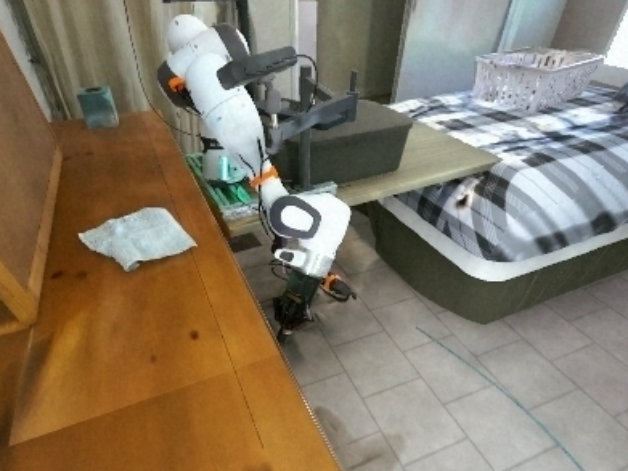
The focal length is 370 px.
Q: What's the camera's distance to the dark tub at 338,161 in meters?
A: 1.33 meters
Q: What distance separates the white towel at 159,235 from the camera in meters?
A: 0.87 meters
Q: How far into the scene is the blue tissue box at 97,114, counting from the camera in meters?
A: 1.50 meters
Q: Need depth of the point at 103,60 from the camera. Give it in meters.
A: 1.94 meters
